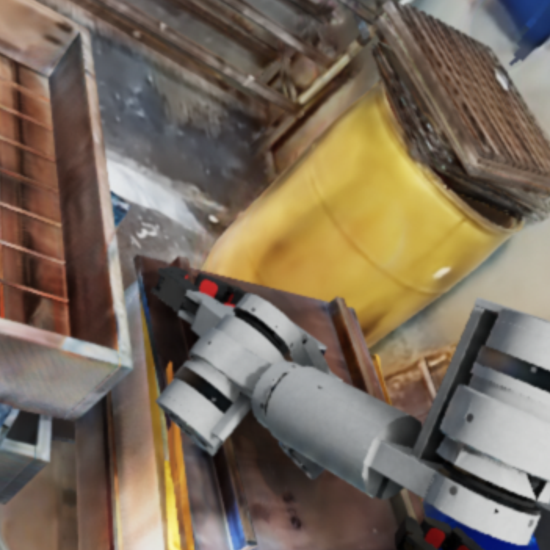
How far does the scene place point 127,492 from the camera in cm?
125.8

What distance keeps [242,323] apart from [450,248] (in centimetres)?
155.0

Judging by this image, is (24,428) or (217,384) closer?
(217,384)

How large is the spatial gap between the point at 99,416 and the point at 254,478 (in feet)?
1.02

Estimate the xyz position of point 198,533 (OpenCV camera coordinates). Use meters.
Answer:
(-0.107, 0.359, 1.144)

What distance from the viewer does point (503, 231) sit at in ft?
7.47

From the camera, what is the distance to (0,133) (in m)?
1.04

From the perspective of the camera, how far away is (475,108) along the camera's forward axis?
2198mm

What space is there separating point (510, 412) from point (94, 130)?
651mm

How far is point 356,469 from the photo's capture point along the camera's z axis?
0.65 metres

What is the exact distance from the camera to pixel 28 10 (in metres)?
1.11

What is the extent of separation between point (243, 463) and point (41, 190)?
519 millimetres

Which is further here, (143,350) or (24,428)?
(143,350)

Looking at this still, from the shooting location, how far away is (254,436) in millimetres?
1326

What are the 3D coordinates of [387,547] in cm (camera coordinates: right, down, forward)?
(18.9, 45.6, 136.9)

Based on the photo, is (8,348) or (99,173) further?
(99,173)

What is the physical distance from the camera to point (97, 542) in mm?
1282
